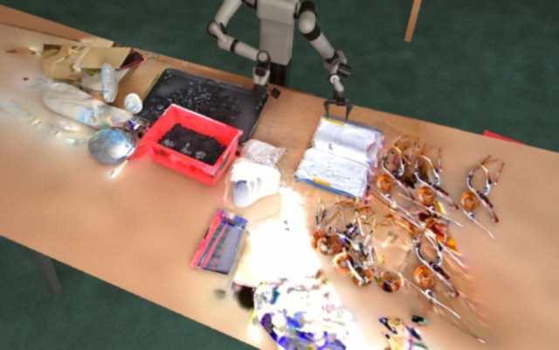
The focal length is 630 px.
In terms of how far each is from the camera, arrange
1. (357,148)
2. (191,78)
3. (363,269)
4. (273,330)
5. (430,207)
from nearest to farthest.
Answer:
(273,330)
(363,269)
(430,207)
(357,148)
(191,78)

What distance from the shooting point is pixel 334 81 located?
9.939 feet

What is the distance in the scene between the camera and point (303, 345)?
95.24 inches

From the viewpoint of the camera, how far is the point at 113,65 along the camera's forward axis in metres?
3.345

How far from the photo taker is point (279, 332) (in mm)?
2455

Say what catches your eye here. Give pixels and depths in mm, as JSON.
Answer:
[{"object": "black tray", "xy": [244, 125], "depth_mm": 3217}, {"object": "shiny grey dome", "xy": [113, 149], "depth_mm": 2975}, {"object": "plastic bag", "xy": [305, 319], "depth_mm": 2490}, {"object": "white container", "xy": [259, 185], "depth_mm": 2902}, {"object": "white rectangular packet", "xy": [324, 169], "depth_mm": 3041}]

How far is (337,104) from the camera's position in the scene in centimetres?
299.4

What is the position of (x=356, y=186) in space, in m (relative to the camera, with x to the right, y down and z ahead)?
(0.363, 0.055, 2.978)

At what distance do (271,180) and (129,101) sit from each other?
0.820m

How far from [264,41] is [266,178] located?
868 mm

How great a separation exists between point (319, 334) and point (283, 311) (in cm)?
16.7

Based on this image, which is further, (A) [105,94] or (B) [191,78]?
(B) [191,78]

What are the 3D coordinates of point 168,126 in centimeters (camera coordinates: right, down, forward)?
(-53.7, -23.4, 305.8)

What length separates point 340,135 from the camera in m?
3.182

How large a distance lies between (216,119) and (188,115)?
225 mm

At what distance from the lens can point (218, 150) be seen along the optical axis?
3.011 metres

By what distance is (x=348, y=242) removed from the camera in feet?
8.696

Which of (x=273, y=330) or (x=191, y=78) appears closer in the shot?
(x=273, y=330)
